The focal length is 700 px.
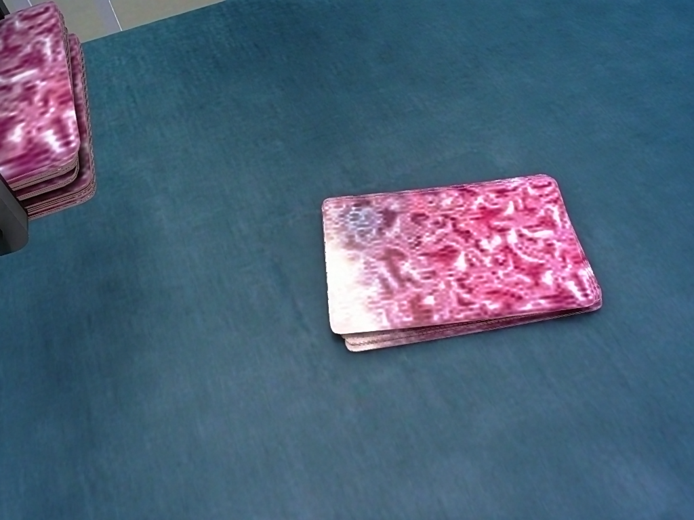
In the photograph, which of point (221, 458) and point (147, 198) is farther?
point (147, 198)

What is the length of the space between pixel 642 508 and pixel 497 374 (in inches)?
2.19

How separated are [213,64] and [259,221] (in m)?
0.101

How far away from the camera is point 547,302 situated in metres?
0.227

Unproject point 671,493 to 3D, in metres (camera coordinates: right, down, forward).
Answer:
(0.092, 0.066, 0.197)

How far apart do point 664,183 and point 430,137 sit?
9.1 cm

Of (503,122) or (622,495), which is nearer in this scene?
(622,495)

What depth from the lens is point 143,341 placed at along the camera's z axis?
0.243 meters

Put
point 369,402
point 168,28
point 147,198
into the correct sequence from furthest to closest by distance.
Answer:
point 168,28
point 147,198
point 369,402

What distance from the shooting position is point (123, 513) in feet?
0.683

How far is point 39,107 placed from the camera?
15.0 cm

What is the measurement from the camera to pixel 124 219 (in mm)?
277

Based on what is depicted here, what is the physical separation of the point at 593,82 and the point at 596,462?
0.548 ft

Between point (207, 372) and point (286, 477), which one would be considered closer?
point (286, 477)

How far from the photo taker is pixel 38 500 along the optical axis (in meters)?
0.213

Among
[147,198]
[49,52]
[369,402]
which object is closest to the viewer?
[49,52]

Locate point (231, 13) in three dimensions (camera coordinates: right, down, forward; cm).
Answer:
(-5.8, -12.5, 35.1)

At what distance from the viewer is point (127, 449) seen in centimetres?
22.0

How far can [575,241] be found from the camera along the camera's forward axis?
9.44 inches

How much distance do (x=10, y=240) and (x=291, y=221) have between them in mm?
136

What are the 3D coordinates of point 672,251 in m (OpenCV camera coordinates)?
(0.114, -0.003, 0.244)

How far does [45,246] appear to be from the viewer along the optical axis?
272mm
